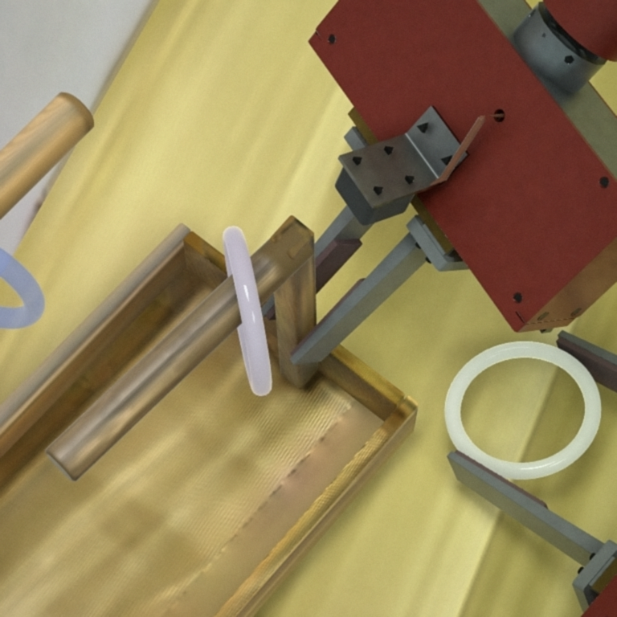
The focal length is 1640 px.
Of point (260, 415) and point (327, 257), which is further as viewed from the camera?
point (260, 415)

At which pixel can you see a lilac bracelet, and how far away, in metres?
[249,344], 0.659 metres

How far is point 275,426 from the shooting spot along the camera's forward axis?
79.2cm

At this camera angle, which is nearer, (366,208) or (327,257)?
(366,208)

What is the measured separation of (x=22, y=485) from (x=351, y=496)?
0.16m

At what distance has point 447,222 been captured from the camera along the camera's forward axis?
672 millimetres

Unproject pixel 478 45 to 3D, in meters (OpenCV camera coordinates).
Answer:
(0.068, -0.105, 0.658)

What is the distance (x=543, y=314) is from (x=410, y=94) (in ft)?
0.35

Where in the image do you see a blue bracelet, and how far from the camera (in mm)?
[29, 296], 580 mm

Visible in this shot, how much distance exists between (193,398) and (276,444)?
4.7cm

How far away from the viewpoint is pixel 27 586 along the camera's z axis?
75.8 centimetres

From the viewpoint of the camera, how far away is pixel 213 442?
31.05 inches

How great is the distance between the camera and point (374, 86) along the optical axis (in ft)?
2.27

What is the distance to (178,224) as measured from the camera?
80.4 centimetres

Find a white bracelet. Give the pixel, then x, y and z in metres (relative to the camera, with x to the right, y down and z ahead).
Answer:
(588,382), at (0.130, 0.035, 0.764)

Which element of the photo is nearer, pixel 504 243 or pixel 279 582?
pixel 504 243

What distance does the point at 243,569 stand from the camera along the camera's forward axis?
762 mm

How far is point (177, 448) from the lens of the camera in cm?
78.7

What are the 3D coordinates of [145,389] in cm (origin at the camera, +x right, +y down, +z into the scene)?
(-6.5, 3.2, 65.0)

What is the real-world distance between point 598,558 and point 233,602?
0.528 ft
